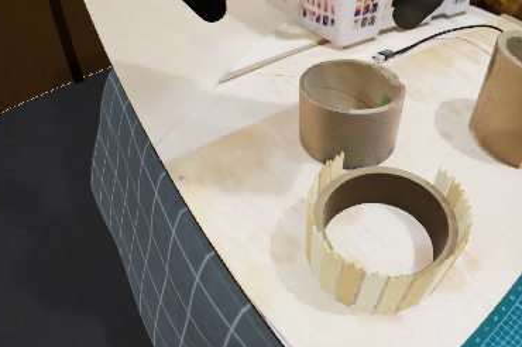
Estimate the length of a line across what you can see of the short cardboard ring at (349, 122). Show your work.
Real size ~ 8.1 cm
Edges: (299, 114), (401, 114)
Apparent size = 401 - 299 = 102 px
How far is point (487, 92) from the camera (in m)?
0.29
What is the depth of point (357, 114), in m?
0.26
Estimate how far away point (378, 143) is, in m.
0.28
